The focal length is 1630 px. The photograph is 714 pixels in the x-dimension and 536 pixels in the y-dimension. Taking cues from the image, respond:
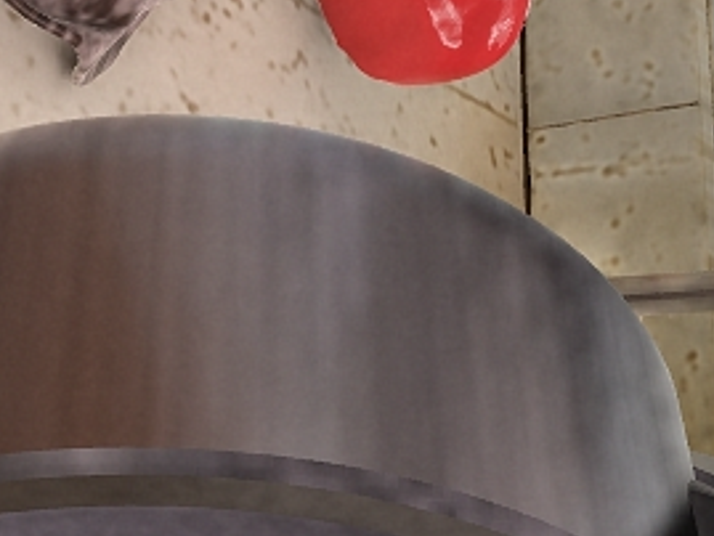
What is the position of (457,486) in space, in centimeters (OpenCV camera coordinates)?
(0.4, 0.9, 7.1)

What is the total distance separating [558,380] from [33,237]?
0.086 feet

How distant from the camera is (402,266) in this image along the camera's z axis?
78 mm

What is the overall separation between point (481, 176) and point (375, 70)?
136 mm

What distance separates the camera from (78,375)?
0.070 metres

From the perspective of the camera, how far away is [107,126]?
0.081 metres

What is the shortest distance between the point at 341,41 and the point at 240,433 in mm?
503

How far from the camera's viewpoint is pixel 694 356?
0.670 metres

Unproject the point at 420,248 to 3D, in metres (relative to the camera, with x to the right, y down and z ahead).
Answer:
(0.003, -0.001, 0.080)

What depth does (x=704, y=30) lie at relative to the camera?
69.7 centimetres

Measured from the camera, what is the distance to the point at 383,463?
2.75 inches

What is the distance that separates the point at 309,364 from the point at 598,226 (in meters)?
0.636

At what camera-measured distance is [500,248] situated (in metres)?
0.083

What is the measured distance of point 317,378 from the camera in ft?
0.235

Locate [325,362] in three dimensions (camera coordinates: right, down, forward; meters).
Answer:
(-0.001, 0.004, 0.072)

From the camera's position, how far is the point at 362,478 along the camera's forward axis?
0.227 feet
